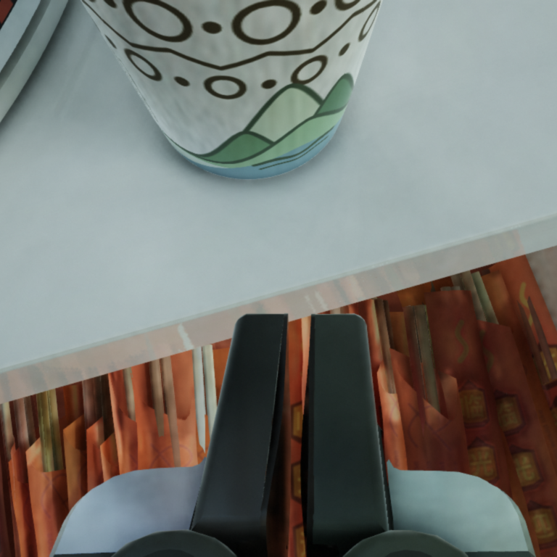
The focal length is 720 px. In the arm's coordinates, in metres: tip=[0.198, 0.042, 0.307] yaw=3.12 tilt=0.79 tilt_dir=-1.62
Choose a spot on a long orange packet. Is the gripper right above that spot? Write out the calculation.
Long orange packet: at (118, 398)
Spot straight below the gripper: (303, 456)
Offset right in the image ≈ -0.082 m
Offset up in the image ≈ 0.025 m
Image right, in the arm's axes = (cos(yaw), sin(yaw)) = (cos(3.12), sin(3.12)) = (-1.000, 0.022)
Image up, in the arm's axes = (-sin(yaw), cos(yaw)) = (-0.022, -1.000)
Move = offset right * image right + offset up * image up = -0.082 * (-1.000, 0.022) + 0.025 * (-0.022, -1.000) = (0.081, -0.027) m
Goal = tip + move = (0.198, 0.042) + (0.081, -0.027) = (0.279, 0.015) m
Distance to move = sqrt(0.081^2 + (-0.027)^2) = 0.085 m
Lined up (within 0.02 m)? 0.085 >= 0.02, so no
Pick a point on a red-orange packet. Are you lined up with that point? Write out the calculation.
Red-orange packet: at (452, 325)
Spot straight below the gripper: (303, 456)
Offset right in the image ≈ 0.069 m
Offset up in the image ≈ 0.059 m
Image right, in the arm's axes = (cos(yaw), sin(yaw)) = (cos(3.12), sin(3.12)) = (-1.000, 0.022)
Image up, in the arm's axes = (-sin(yaw), cos(yaw)) = (-0.022, -1.000)
Move = offset right * image right + offset up * image up = 0.069 * (-1.000, 0.022) + 0.059 * (-0.022, -1.000) = (-0.070, -0.057) m
Goal = tip + move = (0.198, 0.042) + (-0.070, -0.057) = (0.128, -0.015) m
Distance to move = sqrt((-0.070)^2 + (-0.057)^2) = 0.090 m
Lined up (within 0.02 m)? 0.090 >= 0.02, so no
